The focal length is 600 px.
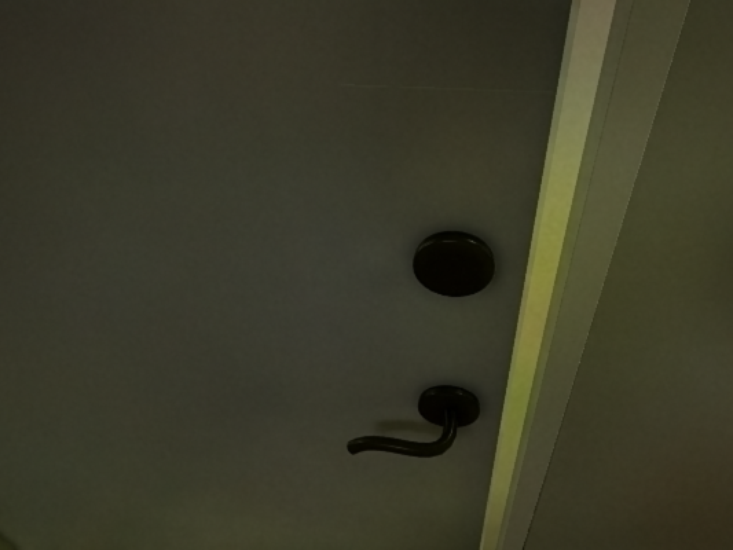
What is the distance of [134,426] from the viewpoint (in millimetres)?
757

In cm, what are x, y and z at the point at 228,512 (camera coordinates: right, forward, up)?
(-20.6, 91.8, -35.6)

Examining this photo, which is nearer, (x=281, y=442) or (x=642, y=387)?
(x=642, y=387)

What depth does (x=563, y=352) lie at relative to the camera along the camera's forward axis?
340mm

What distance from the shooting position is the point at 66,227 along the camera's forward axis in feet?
1.66

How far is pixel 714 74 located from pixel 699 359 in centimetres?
17.2

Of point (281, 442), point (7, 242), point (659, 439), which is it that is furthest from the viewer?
point (281, 442)

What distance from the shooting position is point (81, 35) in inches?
14.76

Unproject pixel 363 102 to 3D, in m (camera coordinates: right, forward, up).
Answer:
(-0.002, 0.373, 0.107)

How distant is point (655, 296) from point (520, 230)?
0.452 feet

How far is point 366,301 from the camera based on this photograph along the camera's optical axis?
511mm

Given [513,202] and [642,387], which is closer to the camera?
[642,387]

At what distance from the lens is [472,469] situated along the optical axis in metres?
0.70

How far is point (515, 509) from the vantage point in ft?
1.64

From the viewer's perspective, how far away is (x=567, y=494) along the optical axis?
0.46m

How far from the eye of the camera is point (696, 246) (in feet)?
0.89

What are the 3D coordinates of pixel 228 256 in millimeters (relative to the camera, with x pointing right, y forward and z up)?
(-112, 499, 15)

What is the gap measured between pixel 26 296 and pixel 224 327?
7.55 inches

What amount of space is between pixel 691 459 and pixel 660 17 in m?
0.31

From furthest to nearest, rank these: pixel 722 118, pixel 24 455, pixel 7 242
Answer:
pixel 24 455
pixel 7 242
pixel 722 118

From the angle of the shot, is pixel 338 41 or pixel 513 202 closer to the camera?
pixel 338 41

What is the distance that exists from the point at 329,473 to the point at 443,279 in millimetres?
410

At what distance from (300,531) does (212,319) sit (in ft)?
1.66
